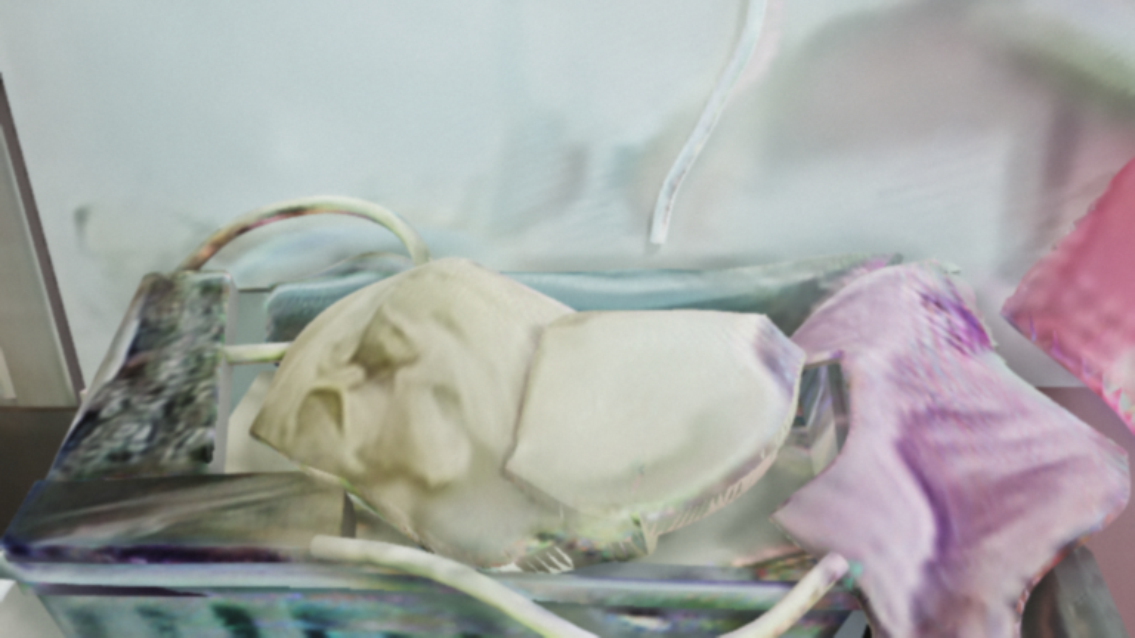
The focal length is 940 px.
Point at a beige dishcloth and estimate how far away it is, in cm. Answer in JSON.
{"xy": [584, 412], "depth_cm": 24.6}
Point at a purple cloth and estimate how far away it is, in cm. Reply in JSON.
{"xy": [977, 458], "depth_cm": 25.8}
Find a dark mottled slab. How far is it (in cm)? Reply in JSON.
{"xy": [130, 403], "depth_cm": 30.7}
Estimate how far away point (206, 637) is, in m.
0.277
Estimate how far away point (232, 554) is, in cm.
25.8
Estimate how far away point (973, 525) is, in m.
0.244
